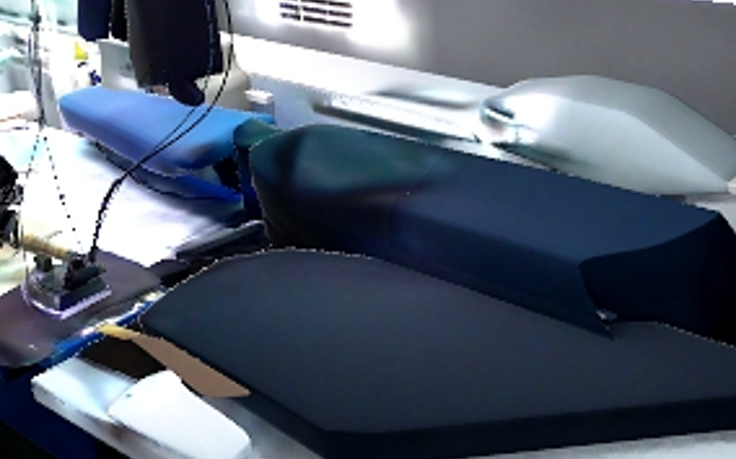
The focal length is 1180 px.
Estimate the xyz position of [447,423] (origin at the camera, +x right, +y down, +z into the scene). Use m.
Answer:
(0.125, 0.307, 1.880)

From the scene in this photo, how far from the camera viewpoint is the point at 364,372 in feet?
6.637

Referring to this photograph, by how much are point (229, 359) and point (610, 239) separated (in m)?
0.701

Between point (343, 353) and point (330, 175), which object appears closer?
point (343, 353)

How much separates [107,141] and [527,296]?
1.352 m

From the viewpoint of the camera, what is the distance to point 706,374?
1.925 metres

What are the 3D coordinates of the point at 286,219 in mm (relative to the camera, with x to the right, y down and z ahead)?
(-177, -23, 2567)

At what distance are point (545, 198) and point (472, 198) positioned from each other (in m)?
0.145

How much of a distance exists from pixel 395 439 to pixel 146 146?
49.33 inches

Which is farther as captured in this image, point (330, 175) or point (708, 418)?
point (330, 175)

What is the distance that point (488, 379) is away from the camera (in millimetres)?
1968

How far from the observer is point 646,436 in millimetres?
1910

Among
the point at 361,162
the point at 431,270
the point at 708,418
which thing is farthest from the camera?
the point at 361,162

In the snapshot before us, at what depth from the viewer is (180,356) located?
2.118 meters

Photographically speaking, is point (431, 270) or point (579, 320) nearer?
point (579, 320)

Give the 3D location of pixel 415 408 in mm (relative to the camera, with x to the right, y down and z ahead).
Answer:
(77, 288, 1917)

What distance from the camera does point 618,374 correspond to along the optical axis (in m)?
1.947

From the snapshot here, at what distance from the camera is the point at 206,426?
6.632 ft

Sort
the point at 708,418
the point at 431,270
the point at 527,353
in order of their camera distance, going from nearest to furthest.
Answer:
the point at 708,418 < the point at 527,353 < the point at 431,270

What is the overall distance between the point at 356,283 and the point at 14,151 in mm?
1393

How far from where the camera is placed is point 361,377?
201.0cm

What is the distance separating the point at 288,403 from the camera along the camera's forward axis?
6.462 feet

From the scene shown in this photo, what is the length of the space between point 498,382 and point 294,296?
0.494m
